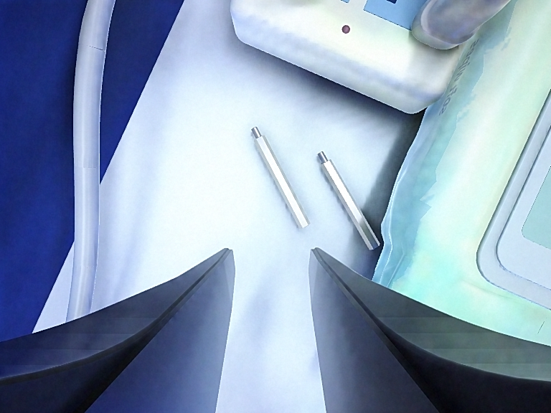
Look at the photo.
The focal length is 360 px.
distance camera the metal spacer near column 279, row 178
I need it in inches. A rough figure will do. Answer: 6
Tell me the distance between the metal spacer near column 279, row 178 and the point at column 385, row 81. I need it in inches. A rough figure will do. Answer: 2
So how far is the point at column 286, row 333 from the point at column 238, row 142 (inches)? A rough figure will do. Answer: 4
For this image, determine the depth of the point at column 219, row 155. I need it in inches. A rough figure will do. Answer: 7
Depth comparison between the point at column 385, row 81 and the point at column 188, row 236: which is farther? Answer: point at column 188, row 236
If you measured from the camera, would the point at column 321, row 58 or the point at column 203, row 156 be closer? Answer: point at column 321, row 58
